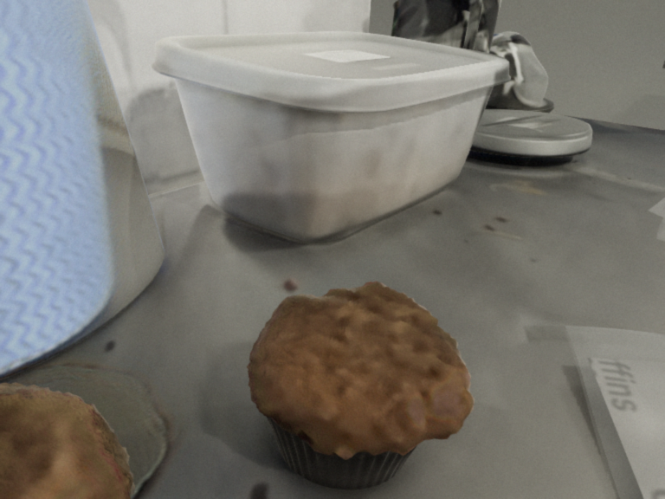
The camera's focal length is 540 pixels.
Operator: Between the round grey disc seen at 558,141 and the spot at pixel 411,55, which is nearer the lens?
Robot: the spot at pixel 411,55
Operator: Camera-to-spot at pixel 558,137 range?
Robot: 55.5 centimetres
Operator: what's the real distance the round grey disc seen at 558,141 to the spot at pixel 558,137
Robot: 0.5 centimetres
